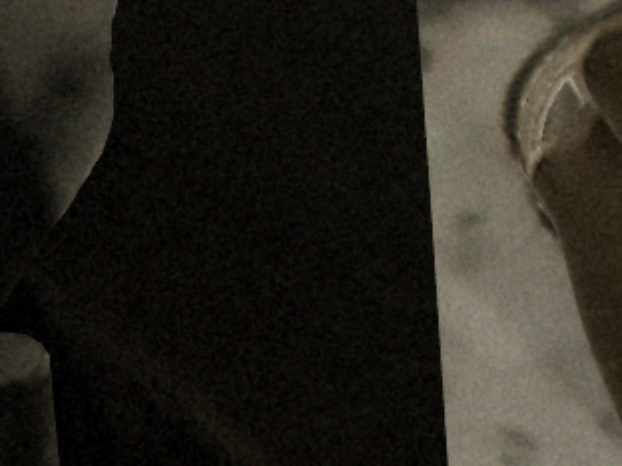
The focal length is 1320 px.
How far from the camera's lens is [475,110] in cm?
46.8

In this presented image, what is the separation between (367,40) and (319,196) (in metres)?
0.056

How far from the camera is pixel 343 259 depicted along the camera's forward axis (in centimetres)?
15.6

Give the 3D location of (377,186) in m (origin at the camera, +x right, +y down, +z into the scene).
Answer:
(0.008, -0.006, 0.179)

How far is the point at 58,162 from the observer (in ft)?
0.261

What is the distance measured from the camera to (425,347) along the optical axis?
6.49 inches

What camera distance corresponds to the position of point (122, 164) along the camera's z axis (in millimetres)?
122

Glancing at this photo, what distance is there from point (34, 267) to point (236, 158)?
46 millimetres

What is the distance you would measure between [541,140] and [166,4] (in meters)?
0.330

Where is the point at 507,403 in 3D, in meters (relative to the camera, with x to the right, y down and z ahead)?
(0.077, 0.069, 0.546)

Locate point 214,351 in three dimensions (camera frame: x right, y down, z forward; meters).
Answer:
(-0.009, 0.011, 0.119)

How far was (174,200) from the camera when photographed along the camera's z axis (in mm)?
127

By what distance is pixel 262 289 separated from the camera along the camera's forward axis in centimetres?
13.4

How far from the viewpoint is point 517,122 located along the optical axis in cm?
47.0

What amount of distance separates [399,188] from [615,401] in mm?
219

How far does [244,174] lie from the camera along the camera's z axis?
0.144 metres
